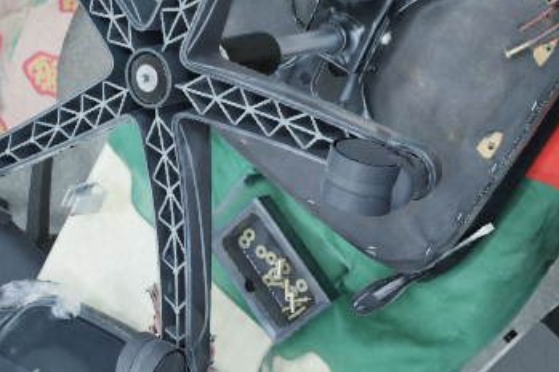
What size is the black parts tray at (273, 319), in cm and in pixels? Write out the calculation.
Actual span ≈ 17.0 cm
Edges: (233, 215), (308, 321)
Span in pixels = √((308 - 233)² + (321 - 215)²) = 130 px
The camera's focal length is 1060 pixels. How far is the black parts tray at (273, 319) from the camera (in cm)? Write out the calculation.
Depth = focal length × actual span / span in pixels = 1060 × 17.0 / 130 = 138.6 cm
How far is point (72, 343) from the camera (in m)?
1.600
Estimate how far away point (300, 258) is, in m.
1.376
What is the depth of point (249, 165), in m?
1.454
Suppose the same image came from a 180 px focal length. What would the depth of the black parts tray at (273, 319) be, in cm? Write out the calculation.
Depth = focal length × actual span / span in pixels = 180 × 17.0 / 130 = 23.5 cm
